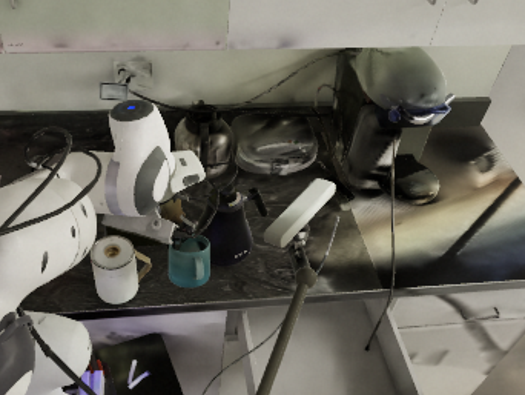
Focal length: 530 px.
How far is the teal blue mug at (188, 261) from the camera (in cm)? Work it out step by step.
Actual span ≈ 8.2 cm
Edges: (168, 261), (210, 261)
Span in the image = 210 - 168 = 42 px
Distance = focal length * actual span / span in the image = 530 * 8.2 / 42 = 103.5 cm
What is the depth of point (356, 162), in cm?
142.0
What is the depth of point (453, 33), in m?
1.102
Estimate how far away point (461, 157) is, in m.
1.602
